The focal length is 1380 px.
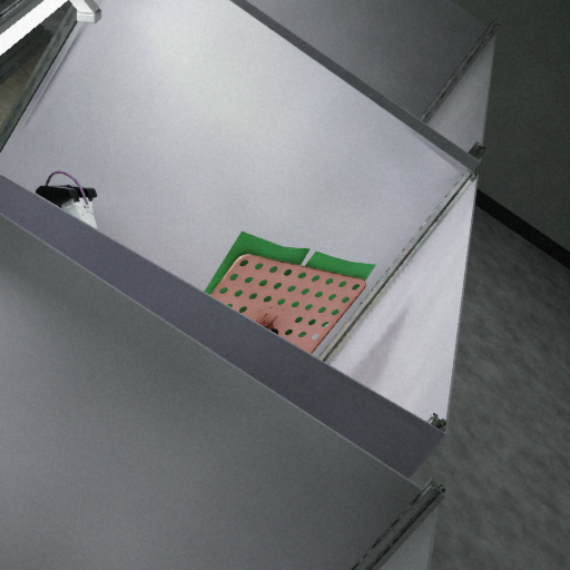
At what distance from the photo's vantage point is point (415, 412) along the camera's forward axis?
2.641 meters

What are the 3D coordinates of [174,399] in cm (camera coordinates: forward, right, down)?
(225.2, -18.1, 18.6)

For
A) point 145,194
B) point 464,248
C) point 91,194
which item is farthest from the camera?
point 145,194

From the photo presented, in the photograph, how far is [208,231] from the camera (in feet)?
12.048

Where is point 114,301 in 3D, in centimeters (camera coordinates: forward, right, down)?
(219.0, -27.1, 2.6)

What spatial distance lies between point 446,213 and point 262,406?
139.6 cm

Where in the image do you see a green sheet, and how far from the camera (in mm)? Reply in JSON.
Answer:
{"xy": [278, 252], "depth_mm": 3067}

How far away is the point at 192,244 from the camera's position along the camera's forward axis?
3.699 meters

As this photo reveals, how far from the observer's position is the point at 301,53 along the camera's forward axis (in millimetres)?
3419

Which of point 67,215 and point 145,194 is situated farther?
point 145,194

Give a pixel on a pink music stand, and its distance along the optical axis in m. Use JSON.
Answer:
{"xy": [287, 317], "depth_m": 3.245}

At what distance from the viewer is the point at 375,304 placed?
3671mm

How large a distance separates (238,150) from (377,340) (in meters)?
0.621

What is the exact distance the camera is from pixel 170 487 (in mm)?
2331

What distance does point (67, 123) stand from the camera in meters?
3.612

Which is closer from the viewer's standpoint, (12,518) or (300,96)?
(12,518)

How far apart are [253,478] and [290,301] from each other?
37.57 inches

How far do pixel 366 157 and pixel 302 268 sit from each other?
49.6 centimetres

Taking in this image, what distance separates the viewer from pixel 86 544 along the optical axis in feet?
7.929
